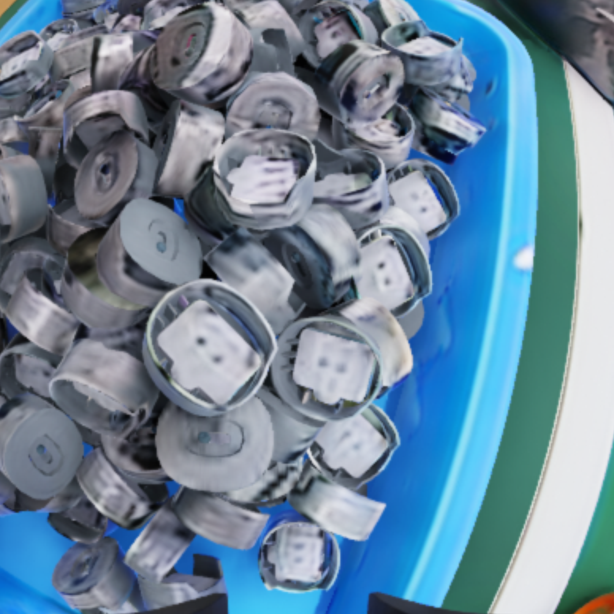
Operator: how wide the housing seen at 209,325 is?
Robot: about 2.8 centimeters
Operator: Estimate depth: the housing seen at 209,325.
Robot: about 8.4 centimeters
